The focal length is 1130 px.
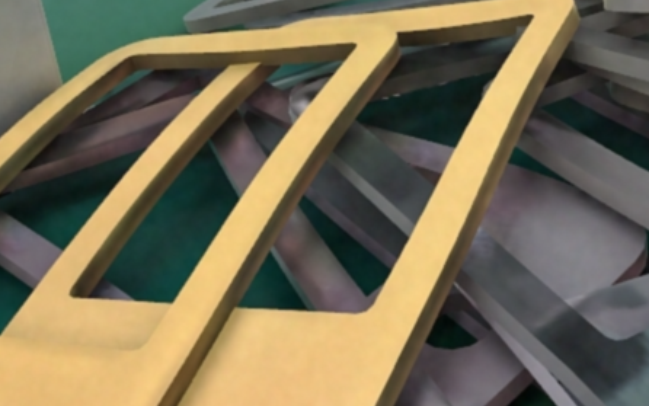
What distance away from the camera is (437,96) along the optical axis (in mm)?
339

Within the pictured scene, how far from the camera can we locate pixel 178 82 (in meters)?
0.338

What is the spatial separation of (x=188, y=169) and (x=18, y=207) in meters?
0.047

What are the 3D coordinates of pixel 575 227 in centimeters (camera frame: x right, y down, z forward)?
(5.5, 0.5, 24.4)

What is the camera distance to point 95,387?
8.36 inches

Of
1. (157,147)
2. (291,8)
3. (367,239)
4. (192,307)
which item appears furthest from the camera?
(291,8)

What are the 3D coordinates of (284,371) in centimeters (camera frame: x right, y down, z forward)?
(-0.7, 3.1, 20.5)

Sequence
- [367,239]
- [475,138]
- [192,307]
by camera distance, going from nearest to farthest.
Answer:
1. [192,307]
2. [475,138]
3. [367,239]

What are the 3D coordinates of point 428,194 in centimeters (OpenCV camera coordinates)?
(2.2, -0.2, 24.1)

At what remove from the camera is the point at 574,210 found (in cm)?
24.9

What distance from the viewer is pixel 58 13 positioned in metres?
0.455

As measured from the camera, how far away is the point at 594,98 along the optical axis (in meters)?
0.315

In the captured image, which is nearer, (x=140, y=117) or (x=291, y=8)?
(x=140, y=117)

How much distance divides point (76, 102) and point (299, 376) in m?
0.143

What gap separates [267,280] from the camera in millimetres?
268

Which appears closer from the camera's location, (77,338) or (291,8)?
(77,338)

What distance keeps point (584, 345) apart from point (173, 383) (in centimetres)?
7.5

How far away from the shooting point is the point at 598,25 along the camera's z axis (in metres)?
0.298

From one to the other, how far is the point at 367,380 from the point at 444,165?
3.62 inches

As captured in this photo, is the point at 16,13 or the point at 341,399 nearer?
the point at 341,399

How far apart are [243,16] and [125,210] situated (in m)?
0.144

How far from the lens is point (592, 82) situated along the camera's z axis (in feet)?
0.943
